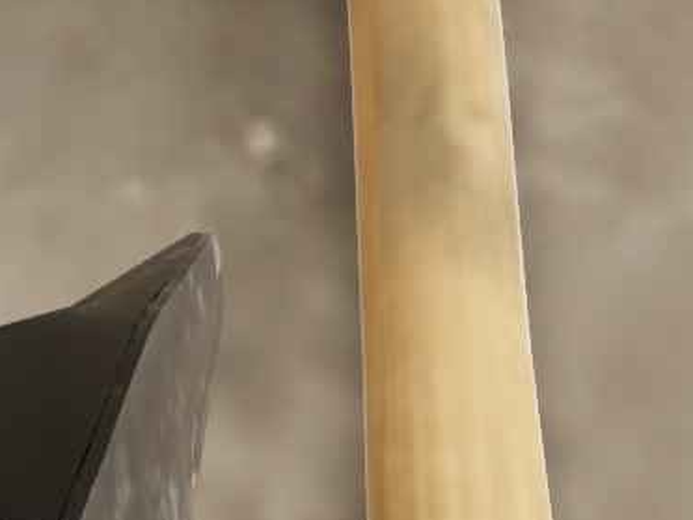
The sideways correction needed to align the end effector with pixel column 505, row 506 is four millimetres right.
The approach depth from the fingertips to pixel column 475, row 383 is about forty-five millimetres.
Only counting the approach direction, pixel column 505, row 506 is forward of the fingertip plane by thirty-two millimetres.
